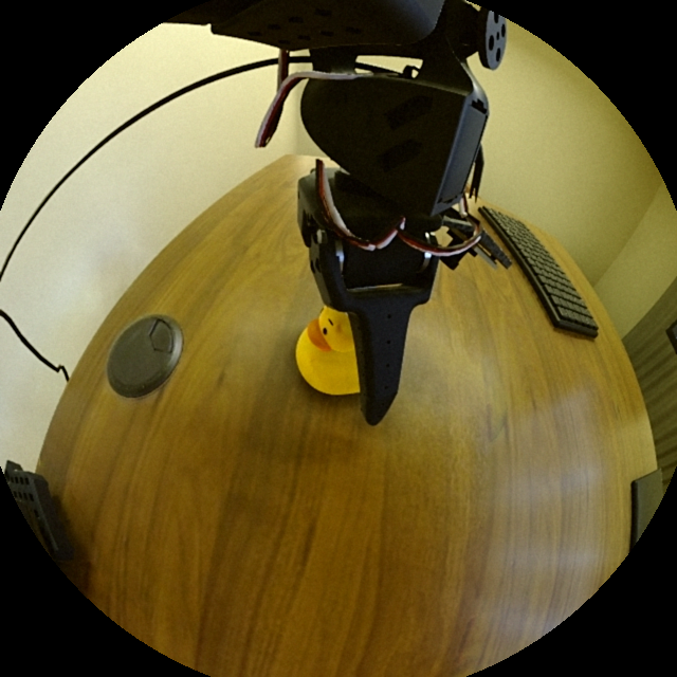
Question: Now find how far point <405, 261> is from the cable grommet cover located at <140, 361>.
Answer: ~175 millimeters

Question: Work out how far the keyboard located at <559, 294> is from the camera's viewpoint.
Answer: ~229 millimeters

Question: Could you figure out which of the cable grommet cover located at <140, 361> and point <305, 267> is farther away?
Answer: Point <305, 267>

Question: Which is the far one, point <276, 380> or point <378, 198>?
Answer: Point <276, 380>

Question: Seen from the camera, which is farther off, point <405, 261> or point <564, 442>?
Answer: Point <564, 442>

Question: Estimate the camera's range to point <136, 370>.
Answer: ~130 millimeters

